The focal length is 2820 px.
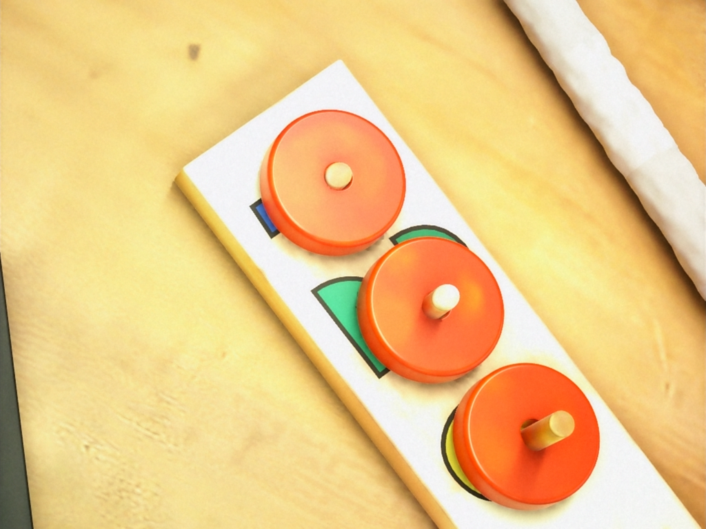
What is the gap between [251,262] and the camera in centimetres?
70.5

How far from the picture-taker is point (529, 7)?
2.452 feet

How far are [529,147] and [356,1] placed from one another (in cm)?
6.0

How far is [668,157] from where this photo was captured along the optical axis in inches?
29.31

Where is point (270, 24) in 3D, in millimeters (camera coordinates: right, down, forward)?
(-22, -63, 737)

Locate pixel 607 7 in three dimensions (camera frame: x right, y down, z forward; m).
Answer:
(0.070, -0.070, 0.770)

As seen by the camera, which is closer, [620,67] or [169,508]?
[169,508]

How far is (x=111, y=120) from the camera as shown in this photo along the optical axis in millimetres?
716

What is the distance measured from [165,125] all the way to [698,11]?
0.159 m

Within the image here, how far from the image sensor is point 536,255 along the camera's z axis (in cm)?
74.2

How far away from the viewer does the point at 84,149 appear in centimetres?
71.1

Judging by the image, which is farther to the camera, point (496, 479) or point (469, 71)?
point (469, 71)

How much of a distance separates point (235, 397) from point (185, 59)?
9.0 cm

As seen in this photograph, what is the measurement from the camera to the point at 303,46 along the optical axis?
738 millimetres

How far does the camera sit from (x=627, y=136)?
0.743 metres

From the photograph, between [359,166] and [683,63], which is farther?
[683,63]

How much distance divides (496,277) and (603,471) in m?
0.057
